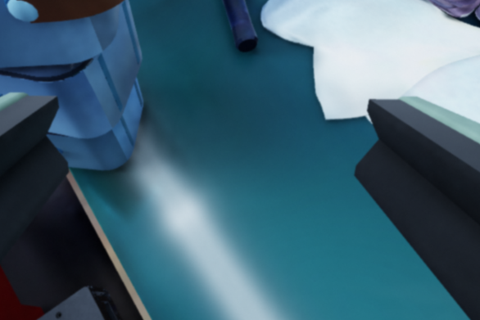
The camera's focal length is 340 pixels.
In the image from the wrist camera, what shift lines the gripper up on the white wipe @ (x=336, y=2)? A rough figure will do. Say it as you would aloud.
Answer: right fourteen centimetres, up two centimetres
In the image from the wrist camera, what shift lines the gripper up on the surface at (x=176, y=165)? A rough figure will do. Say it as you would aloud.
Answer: left three centimetres, down ten centimetres
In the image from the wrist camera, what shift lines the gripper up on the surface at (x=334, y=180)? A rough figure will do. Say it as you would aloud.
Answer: right ten centimetres, down eleven centimetres
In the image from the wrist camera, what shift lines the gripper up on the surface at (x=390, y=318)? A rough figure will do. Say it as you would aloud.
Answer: right thirteen centimetres, down seventeen centimetres
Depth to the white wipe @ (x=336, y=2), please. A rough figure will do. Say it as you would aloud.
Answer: thirty-seven centimetres
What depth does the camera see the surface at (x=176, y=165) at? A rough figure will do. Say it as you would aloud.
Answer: twenty-nine centimetres
